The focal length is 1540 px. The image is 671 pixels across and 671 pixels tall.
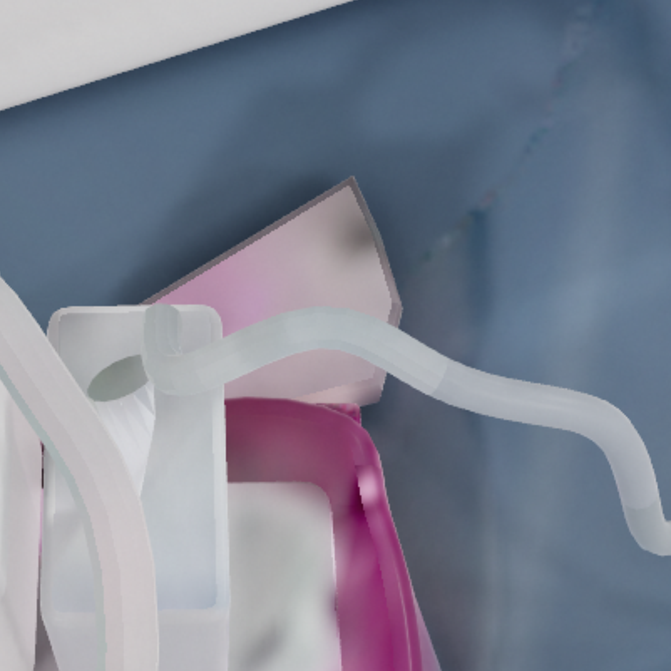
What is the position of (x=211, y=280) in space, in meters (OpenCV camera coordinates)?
(-0.022, -0.010, 0.272)

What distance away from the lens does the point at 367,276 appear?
0.900 feet

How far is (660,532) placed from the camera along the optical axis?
0.574ft

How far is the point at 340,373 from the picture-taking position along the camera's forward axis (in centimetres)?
26.4

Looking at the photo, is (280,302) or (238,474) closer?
(238,474)

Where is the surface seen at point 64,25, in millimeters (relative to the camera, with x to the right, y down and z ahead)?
(-49, -56, 279)

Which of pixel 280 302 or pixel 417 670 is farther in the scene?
pixel 280 302

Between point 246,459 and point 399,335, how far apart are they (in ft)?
0.289

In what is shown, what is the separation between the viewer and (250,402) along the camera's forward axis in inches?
9.19

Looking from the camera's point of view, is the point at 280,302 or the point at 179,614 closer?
the point at 179,614

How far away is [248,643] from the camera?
0.214 meters

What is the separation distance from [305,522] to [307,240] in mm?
70

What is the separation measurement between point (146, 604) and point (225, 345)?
0.038 m

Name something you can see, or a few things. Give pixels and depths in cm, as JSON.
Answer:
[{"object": "white cable", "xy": [114, 531], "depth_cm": 11.1}]

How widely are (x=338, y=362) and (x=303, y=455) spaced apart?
0.039m

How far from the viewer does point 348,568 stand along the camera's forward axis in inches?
8.72

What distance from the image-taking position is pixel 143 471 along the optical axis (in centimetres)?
16.9

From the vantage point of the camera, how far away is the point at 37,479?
0.710 feet
